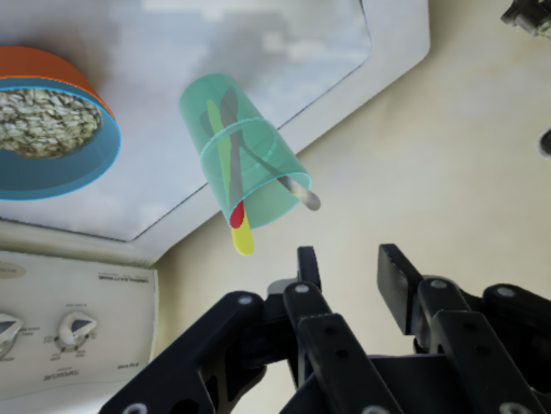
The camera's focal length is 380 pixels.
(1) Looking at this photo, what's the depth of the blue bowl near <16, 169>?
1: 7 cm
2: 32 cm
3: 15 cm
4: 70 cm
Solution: 2
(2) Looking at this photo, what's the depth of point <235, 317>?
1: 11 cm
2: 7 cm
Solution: 1
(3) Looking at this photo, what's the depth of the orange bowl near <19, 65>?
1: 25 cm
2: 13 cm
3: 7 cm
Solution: 1
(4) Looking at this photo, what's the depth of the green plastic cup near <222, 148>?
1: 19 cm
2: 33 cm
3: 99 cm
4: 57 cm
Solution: 2
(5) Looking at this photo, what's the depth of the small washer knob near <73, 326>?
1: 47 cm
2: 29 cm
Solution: 1
